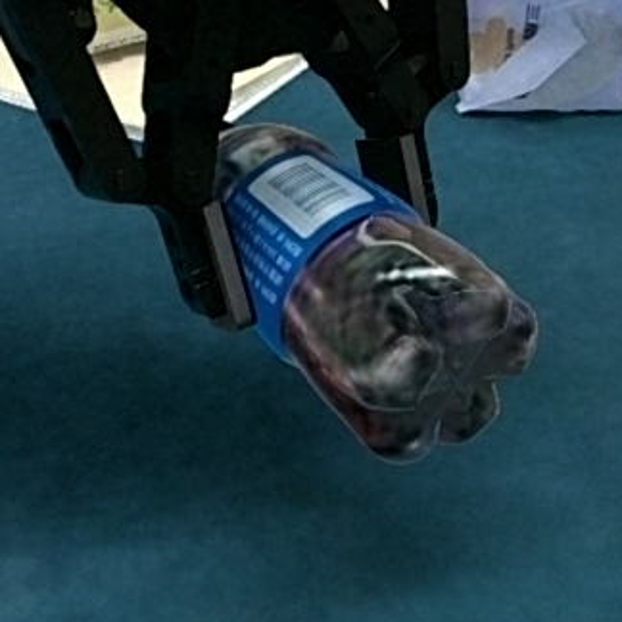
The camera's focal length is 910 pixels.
Input: Say the depth of the point at (411, 513). (Unit: mm) Use a full sentence.
Output: The point at (411, 513) has a depth from the camera of 313 mm.
Input: Say the depth of the small soda bottle at pixel (365, 262). (Unit: mm) Use a full sentence.
Output: The small soda bottle at pixel (365, 262) has a depth from the camera of 235 mm.
Input: Say the depth of the point at (319, 171). (Unit: mm) Use a full sentence.
Output: The point at (319, 171) has a depth from the camera of 266 mm.
